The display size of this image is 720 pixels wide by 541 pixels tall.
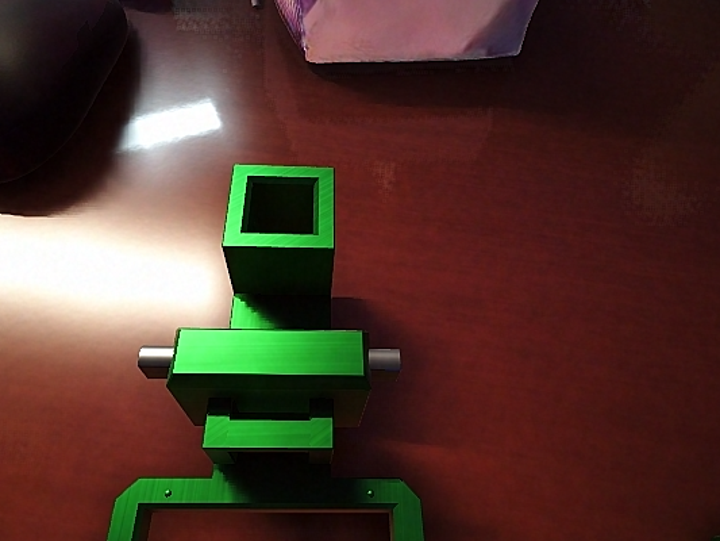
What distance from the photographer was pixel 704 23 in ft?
0.805

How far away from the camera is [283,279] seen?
0.114 meters

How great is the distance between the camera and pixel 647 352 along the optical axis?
0.151 metres

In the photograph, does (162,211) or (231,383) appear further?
(162,211)

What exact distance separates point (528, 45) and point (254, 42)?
0.122 m

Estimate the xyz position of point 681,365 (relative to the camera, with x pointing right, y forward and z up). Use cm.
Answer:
(9.5, 15.0, -2.8)

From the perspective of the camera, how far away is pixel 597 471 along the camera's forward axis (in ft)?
0.433

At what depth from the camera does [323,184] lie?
11.4cm

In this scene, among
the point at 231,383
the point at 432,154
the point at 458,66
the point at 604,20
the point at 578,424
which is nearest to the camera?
the point at 231,383

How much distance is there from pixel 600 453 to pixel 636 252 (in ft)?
0.236

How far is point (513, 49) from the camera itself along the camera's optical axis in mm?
211

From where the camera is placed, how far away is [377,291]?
6.02 inches

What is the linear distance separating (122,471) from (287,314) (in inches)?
2.28

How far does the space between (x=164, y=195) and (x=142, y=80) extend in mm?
61

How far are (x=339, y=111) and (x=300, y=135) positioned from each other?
0.81 inches

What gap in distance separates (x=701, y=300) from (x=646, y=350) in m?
0.030

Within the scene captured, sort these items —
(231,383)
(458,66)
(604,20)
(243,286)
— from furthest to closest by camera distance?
1. (604,20)
2. (458,66)
3. (243,286)
4. (231,383)

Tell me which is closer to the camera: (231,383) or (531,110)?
(231,383)

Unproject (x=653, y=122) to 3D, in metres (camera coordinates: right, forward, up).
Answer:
(0.118, 0.205, 0.060)

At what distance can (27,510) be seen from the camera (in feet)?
0.372

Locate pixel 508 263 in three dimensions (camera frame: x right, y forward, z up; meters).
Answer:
(0.048, 0.163, 0.002)

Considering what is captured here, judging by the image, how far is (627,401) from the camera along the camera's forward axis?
5.62 inches

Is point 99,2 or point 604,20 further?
point 604,20
